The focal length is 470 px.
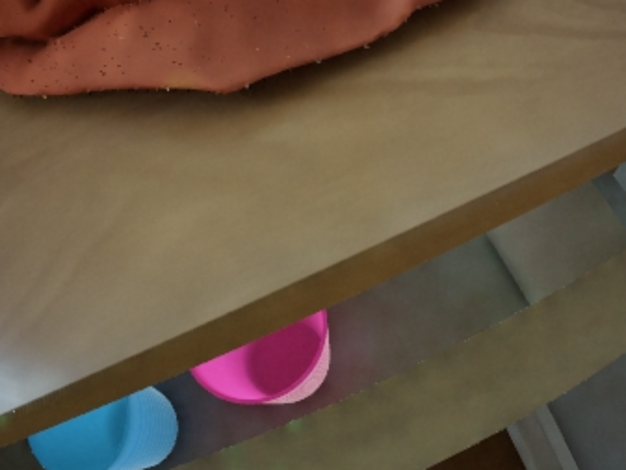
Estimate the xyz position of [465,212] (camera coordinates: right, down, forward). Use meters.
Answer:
(0.034, -0.005, 0.101)

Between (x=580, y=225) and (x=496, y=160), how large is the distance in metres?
0.129

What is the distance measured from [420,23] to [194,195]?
81 mm

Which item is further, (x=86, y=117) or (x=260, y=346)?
(x=260, y=346)

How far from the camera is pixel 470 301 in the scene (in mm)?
301

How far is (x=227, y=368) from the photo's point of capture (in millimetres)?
269

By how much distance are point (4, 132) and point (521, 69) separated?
0.167m

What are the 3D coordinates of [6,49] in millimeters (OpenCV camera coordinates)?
(-119, -74, 147)

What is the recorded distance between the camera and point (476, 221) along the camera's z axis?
0.356 ft

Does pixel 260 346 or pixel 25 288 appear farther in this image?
pixel 260 346

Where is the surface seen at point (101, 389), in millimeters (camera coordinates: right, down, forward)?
(-52, 37, 103)

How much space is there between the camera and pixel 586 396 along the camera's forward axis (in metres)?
0.452

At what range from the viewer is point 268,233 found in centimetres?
10.2

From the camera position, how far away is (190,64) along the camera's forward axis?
11.1 cm

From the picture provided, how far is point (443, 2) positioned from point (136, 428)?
9.43 inches

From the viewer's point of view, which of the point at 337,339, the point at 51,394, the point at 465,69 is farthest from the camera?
the point at 337,339

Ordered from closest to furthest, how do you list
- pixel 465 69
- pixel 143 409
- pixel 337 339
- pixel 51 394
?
1. pixel 51 394
2. pixel 465 69
3. pixel 143 409
4. pixel 337 339

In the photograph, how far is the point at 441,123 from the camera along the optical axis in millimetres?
108

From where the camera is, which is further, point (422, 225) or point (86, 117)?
point (86, 117)

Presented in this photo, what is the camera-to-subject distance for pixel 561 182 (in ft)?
0.364

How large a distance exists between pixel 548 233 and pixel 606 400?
304 mm

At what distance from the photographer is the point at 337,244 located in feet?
0.323

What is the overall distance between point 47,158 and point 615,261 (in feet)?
0.597
